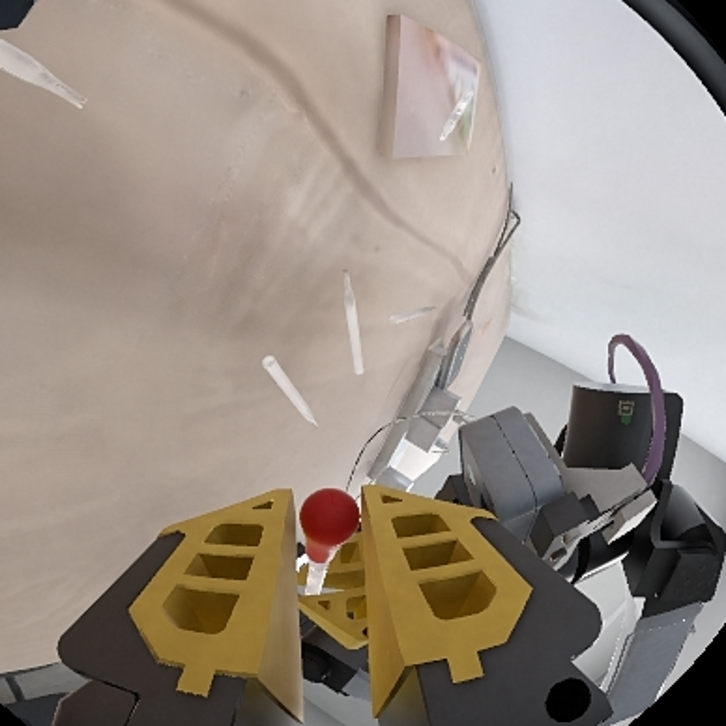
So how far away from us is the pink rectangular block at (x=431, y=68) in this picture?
14.7 centimeters.
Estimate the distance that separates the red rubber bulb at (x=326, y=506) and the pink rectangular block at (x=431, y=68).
23.1 centimeters.
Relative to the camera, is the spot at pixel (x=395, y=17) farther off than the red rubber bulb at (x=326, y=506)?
Yes.
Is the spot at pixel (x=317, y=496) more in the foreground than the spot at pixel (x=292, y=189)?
Yes.
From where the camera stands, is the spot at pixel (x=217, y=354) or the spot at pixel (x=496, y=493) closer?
The spot at pixel (x=496, y=493).
